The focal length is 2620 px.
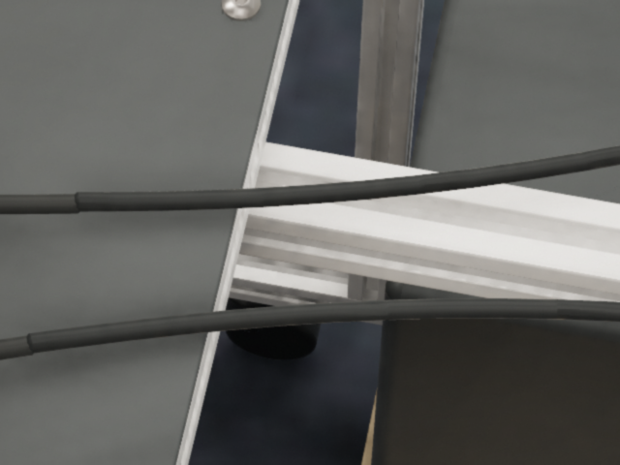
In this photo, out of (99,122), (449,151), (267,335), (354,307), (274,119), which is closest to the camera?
(354,307)

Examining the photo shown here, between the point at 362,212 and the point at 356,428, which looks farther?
the point at 356,428

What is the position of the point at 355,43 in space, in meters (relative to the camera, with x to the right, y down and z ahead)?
(0.022, -0.092, 1.276)

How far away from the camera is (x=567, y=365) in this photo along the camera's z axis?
83.0 centimetres

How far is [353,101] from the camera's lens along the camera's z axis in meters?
1.259

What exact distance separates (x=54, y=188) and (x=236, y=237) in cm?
4.3

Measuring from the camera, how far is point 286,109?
1257 millimetres

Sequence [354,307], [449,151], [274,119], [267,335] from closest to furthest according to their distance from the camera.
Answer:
[354,307] → [449,151] → [267,335] → [274,119]

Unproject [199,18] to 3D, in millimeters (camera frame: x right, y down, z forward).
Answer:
(-25, -48, 588)

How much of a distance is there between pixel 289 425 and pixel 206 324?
0.655 metres

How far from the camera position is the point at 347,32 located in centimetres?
127.9

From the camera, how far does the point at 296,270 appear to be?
1134 mm

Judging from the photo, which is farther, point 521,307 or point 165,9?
point 165,9

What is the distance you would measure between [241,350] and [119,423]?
0.654 meters

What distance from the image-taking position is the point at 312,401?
118.1cm

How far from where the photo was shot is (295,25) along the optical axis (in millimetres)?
1280

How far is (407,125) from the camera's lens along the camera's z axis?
39.04 inches

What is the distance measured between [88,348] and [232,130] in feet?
0.200

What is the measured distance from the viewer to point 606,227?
590 mm

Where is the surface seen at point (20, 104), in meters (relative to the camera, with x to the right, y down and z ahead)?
(-0.064, -0.028, 0.576)

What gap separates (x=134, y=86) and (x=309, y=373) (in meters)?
0.617

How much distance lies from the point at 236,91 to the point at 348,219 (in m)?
0.039
